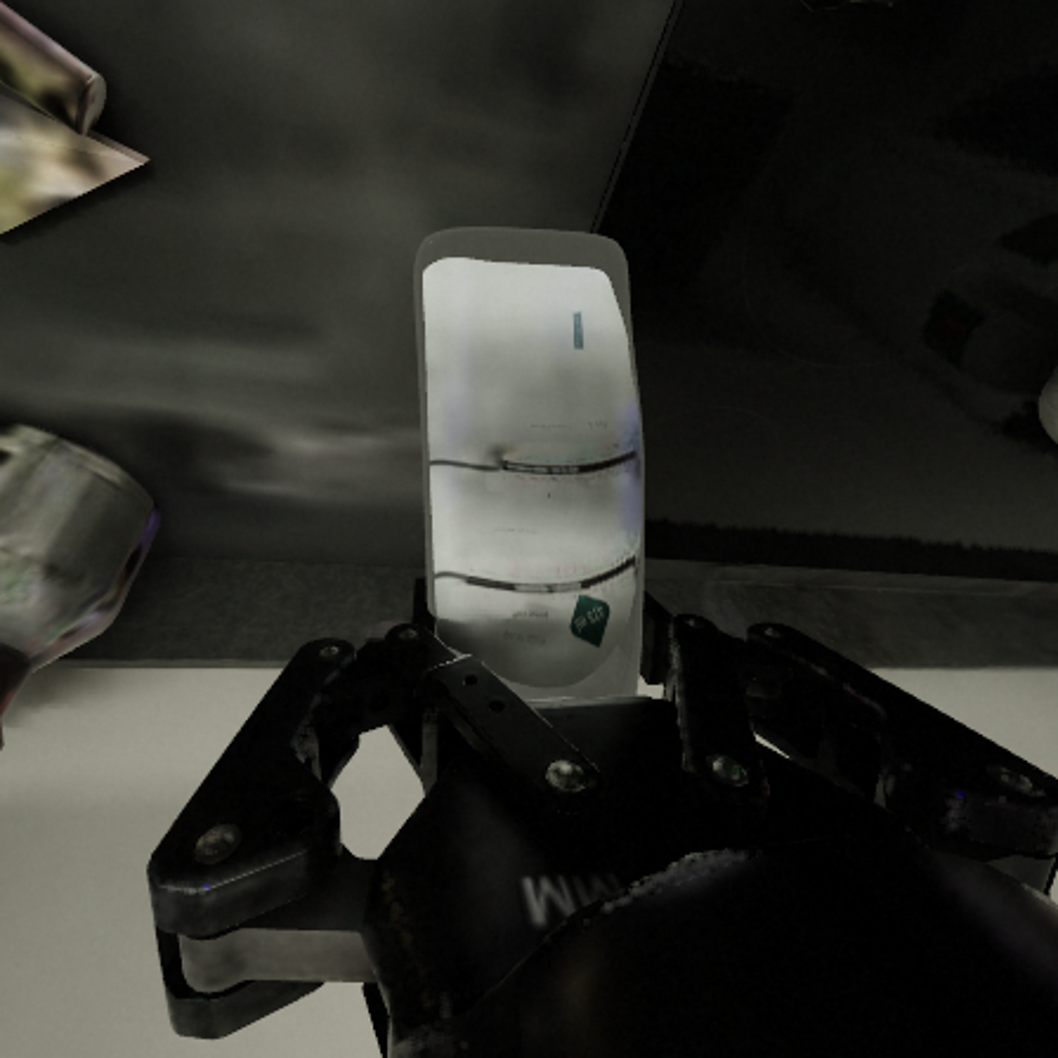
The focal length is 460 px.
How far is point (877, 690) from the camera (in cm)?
9.7
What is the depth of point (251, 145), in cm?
20.5
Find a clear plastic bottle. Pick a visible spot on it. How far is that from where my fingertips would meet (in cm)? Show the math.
Where the fingertips would meet: at (519, 597), depth ≈ 17.3 cm
Clear plastic bottle: at (553, 383), depth ≈ 13.3 cm
Forward = object depth − fingertip depth = 13.3 − 17.3 = -4.0 cm
Right of the fingertips ≈ 0.7 cm
Down from the fingertips ≈ -7.0 cm
Straight-line distance = √(forward² + right² + down²) = √((-4.0)² + 0.7² + (-7.0)²) = 8.1 cm
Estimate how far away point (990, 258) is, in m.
0.263
